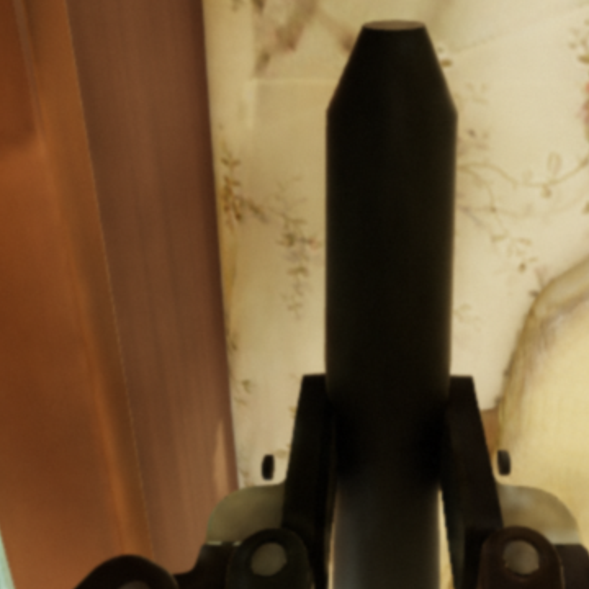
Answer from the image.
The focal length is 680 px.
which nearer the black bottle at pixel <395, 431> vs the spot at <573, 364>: black bottle at pixel <395, 431>
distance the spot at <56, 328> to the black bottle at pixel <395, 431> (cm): 17
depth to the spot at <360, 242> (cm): 11
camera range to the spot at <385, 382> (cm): 12
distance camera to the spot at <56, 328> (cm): 26
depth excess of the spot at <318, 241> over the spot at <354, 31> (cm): 6
